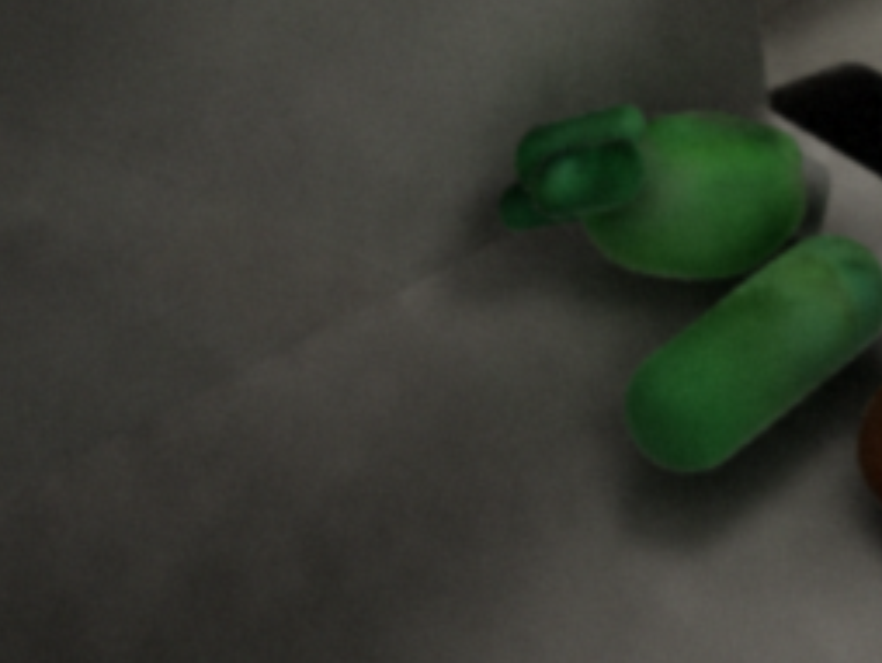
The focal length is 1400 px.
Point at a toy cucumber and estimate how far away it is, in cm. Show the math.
Pixel: (807, 303)
Edges: (639, 445), (877, 259)
Span in pixels = sqrt((877 - 639)^2 + (445 - 259)^2) = 302 px
True span: about 5.2 cm
Distance = focal length * true span / span in pixels = 1400 * 5.2 / 302 = 24.1 cm
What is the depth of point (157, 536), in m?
0.245
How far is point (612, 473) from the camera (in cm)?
23.3
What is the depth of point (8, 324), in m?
0.247
